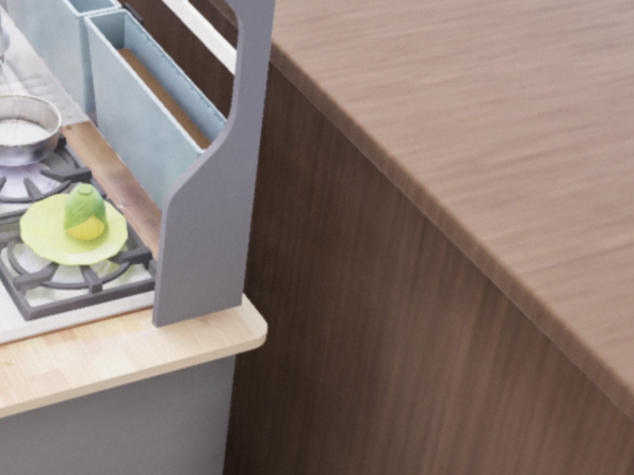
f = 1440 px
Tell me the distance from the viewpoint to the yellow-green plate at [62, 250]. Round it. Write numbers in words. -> one hundred twenty-nine centimetres
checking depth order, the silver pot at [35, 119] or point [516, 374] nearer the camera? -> point [516, 374]
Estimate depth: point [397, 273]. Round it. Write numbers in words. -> one hundred thirty-three centimetres
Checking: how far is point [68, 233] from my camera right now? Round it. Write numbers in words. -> one hundred thirty centimetres
